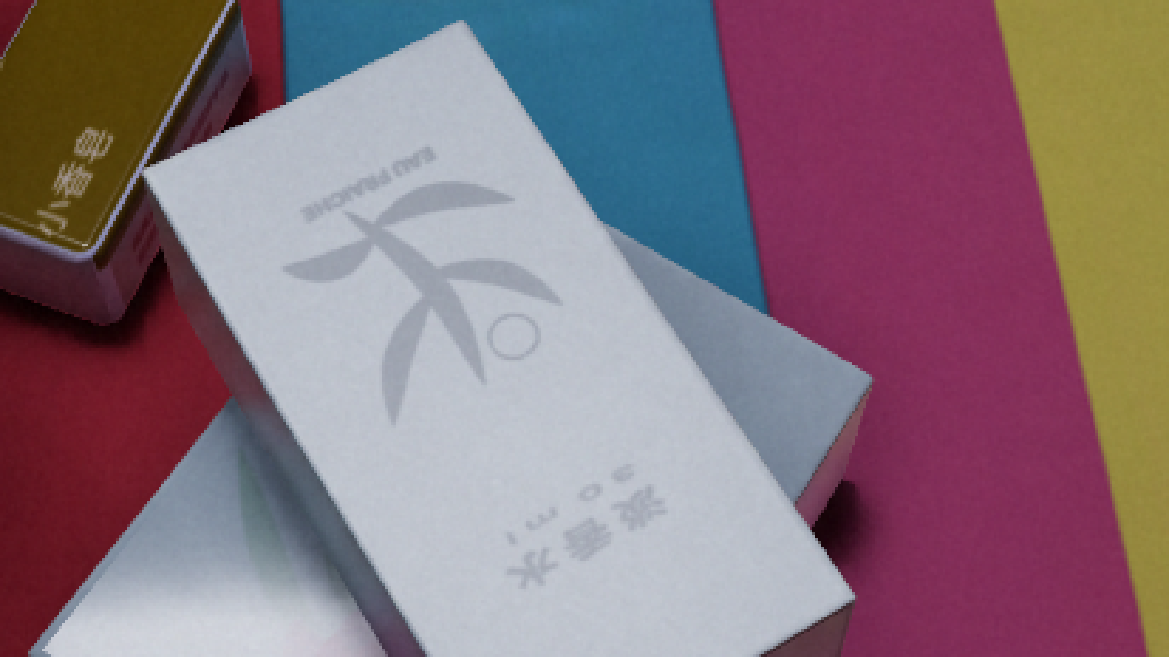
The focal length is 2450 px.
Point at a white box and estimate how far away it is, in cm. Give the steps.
Location: (411, 366)
Edge pixels: (317, 537), (670, 328)
Size in pixels = √((670 - 317)² + (537 - 328)²) = 410 px
Actual size ≈ 4.7 cm
Depth = focal length · actual size / size in pixels = 2450 · 4.7 / 410 = 28.1 cm
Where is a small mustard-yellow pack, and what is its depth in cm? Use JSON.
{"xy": [108, 21], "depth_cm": 33.4}
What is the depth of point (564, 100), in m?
0.36
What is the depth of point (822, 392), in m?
0.30
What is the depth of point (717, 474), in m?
0.26
